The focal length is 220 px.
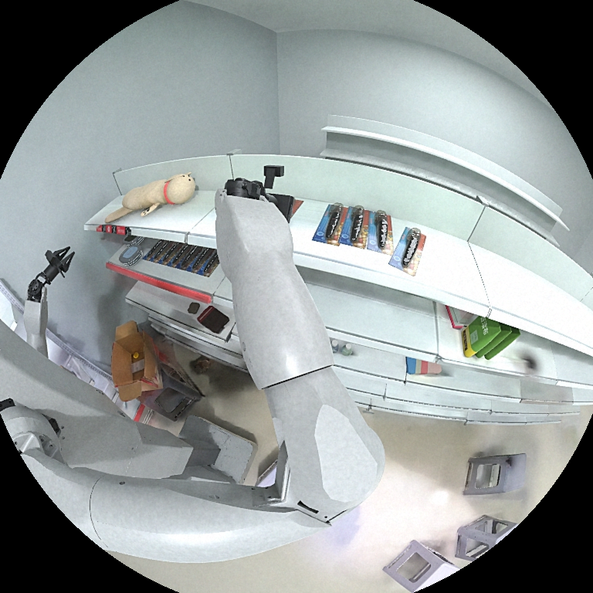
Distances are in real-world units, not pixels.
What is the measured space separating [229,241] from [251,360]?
6.28 inches

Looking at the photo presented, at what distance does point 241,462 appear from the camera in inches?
41.04

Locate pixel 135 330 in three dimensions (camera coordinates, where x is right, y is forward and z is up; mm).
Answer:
(-1020, 1120, -218)

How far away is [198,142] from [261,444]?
8.793ft

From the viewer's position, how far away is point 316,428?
6.78 inches

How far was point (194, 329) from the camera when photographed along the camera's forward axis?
1076 millimetres

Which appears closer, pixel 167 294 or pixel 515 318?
pixel 515 318

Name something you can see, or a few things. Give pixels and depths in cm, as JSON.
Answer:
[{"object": "cream plush toy", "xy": [171, 190], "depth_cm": 64.8}, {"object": "open brown cardboard carton", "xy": [150, 374], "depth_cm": 101.5}, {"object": "stool", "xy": [173, 383], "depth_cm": 123.6}]

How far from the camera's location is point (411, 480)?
3.513 ft

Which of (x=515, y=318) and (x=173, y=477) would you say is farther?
(x=173, y=477)

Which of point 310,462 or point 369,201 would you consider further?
point 369,201

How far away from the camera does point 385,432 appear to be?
135.0 centimetres

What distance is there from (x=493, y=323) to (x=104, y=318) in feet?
7.385

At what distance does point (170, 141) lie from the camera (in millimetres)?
1320

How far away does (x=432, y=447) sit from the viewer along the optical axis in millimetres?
1214

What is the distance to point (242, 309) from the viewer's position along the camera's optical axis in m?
0.241

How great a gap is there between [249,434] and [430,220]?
167.4cm

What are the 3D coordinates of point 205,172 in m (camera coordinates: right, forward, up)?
(-0.366, 0.736, 0.500)
